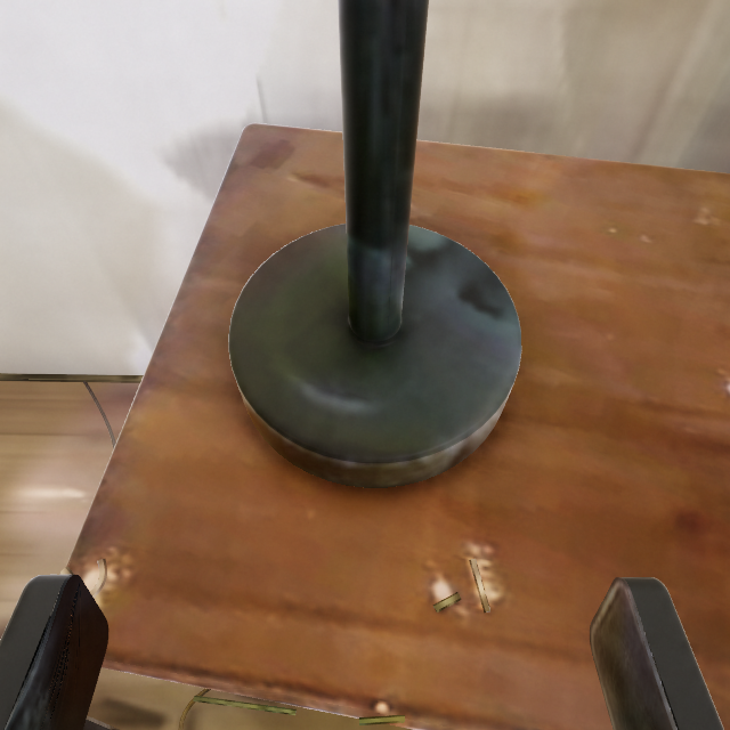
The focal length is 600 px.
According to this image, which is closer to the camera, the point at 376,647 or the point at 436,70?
the point at 376,647

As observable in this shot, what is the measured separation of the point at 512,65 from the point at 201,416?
378 millimetres

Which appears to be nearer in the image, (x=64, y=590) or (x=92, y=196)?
(x=64, y=590)

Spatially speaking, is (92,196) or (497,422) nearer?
(497,422)

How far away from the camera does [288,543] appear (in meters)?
0.281

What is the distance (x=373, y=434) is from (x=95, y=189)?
477 mm

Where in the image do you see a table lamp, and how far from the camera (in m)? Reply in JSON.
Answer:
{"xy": [366, 362], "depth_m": 0.291}

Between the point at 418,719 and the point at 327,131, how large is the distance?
1.233ft

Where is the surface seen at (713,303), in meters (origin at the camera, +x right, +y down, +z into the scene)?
(0.207, -0.036, 0.356)

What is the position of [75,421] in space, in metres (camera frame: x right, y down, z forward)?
(-0.425, 0.083, 0.879)

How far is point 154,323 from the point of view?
0.796 metres

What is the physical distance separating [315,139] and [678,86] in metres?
0.309

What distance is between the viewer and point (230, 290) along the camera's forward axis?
0.362m

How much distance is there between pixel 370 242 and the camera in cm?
23.6

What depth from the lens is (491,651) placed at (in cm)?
25.7

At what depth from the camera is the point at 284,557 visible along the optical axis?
278mm

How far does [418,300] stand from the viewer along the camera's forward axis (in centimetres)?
31.1

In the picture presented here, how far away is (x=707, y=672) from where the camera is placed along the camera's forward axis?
25.3cm
